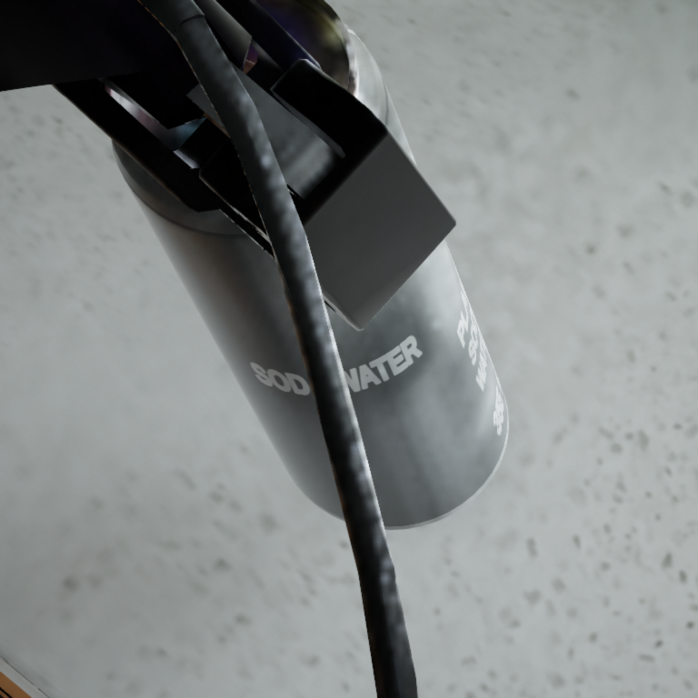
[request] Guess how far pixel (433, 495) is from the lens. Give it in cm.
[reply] 64.3 centimeters.
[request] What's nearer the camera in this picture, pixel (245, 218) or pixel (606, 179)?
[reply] Pixel (245, 218).
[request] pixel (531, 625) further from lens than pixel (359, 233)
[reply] Yes.
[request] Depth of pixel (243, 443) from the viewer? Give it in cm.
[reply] 72.8 centimeters.
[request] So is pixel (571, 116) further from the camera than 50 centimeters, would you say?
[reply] Yes.
